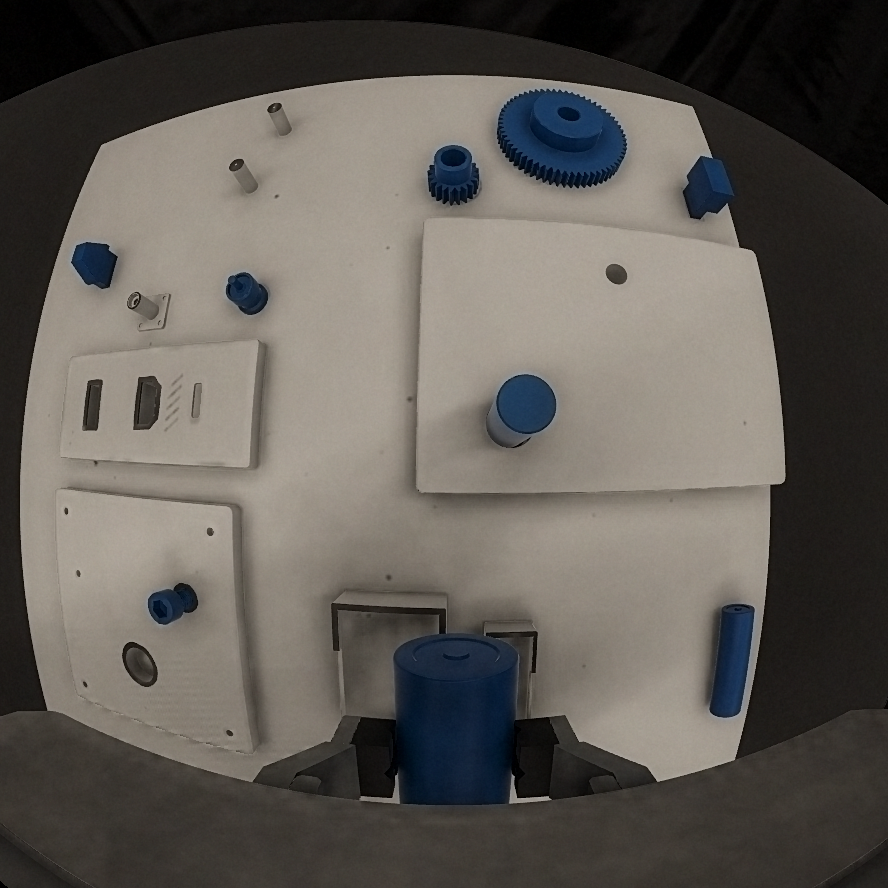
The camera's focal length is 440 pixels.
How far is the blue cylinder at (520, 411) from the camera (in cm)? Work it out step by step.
Actual size: about 1.5 cm
Opposite edges: (503, 384), (534, 434)
Size in the image = sqrt((534 - 503)^2 + (434 - 384)^2) = 59 px
Distance = focal length * actual size / size in the image = 440 * 1.5 / 59 = 11.2 cm
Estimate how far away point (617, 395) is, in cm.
15.1
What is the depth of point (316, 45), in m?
0.202
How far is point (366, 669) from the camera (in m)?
0.148
